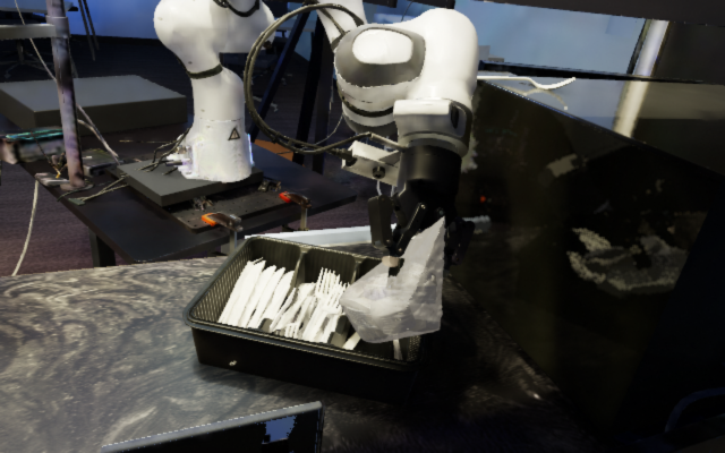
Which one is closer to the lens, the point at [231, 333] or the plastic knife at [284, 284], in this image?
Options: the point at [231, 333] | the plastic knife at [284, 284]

the point at [231, 333]

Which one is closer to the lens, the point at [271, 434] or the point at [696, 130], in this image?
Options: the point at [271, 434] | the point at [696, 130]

the point at [271, 434]

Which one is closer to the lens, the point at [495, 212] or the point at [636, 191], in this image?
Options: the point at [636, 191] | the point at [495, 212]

the point at [636, 191]

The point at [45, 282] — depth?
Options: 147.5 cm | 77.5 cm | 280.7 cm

77.5 cm

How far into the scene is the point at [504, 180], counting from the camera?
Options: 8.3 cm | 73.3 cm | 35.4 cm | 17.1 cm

73.3 cm

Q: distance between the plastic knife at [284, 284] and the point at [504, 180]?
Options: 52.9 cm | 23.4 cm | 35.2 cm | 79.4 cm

35.2 cm

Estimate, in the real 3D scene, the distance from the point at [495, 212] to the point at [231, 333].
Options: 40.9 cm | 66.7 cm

40.9 cm

